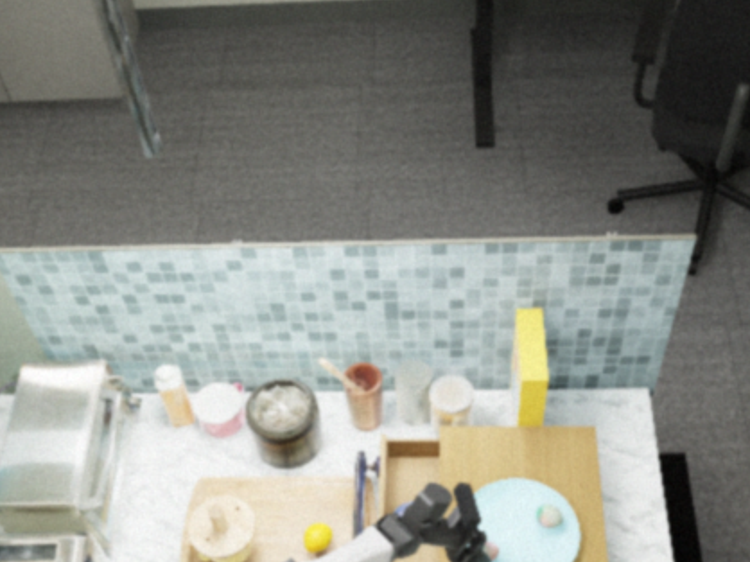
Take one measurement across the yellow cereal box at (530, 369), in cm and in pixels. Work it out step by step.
True size ≈ 25.4 cm
Edges: (530, 308), (530, 425)
Apparent size = 425 − 308 = 117 px
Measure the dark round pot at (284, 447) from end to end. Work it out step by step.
True size ≈ 20.8 cm
Edges: (275, 378), (293, 468)
Apparent size = √((293 − 275)² + (468 − 378)²) = 92 px
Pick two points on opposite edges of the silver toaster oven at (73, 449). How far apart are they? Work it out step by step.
True size ≈ 27.5 cm
Edges: (5, 436), (127, 460)
Apparent size = √((127 − 5)² + (460 − 436)²) = 124 px
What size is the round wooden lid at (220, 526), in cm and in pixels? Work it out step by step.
True size ≈ 14.4 cm
Edges: (188, 526), (256, 526)
Apparent size = 256 − 188 = 68 px
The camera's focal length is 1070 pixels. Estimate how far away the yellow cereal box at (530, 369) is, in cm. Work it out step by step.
Distance = focal length × true size / apparent size = 1070 × 25.4 / 117 = 232.3 cm
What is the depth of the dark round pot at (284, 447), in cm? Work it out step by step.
Distance = focal length × true size / apparent size = 1070 × 20.8 / 92 = 241.9 cm
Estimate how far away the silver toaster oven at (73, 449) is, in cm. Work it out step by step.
Distance = focal length × true size / apparent size = 1070 × 27.5 / 124 = 237.3 cm
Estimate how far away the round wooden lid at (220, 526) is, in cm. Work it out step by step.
Distance = focal length × true size / apparent size = 1070 × 14.4 / 68 = 226.6 cm
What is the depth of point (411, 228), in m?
3.780
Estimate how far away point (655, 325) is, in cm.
234.9
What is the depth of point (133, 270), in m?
2.250
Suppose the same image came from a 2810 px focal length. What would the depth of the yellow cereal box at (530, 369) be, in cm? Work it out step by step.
Distance = focal length × true size / apparent size = 2810 × 25.4 / 117 = 610.0 cm
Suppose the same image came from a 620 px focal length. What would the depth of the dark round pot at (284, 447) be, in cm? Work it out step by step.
Distance = focal length × true size / apparent size = 620 × 20.8 / 92 = 140.2 cm
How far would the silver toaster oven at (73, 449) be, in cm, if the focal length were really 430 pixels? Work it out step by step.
Distance = focal length × true size / apparent size = 430 × 27.5 / 124 = 95.4 cm
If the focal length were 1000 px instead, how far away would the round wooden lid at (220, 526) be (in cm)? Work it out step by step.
Distance = focal length × true size / apparent size = 1000 × 14.4 / 68 = 211.8 cm
